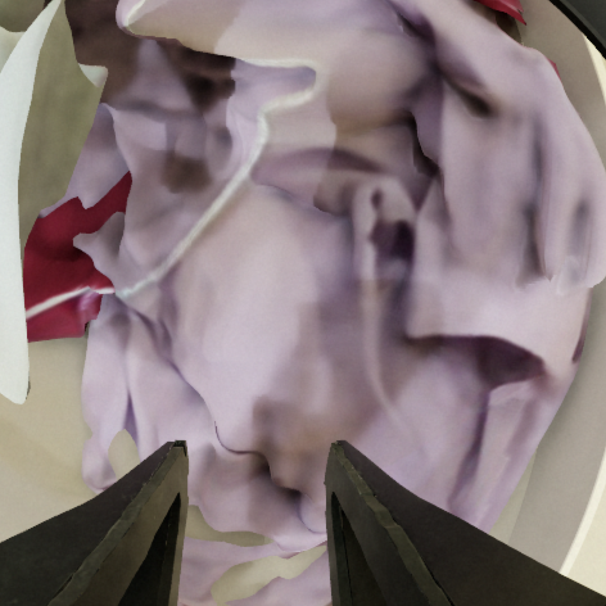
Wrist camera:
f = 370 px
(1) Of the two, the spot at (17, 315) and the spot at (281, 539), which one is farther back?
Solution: The spot at (281, 539) lies farther out.
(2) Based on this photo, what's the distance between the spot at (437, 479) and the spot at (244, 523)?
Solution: Close to 112mm.
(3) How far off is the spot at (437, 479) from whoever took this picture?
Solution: The depth is 189mm.
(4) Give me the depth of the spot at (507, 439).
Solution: The spot at (507, 439) sits about 196mm away.
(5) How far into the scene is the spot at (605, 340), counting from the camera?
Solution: The spot at (605, 340) sits about 167mm away.
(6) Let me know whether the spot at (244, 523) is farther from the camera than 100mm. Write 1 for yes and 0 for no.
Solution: 1
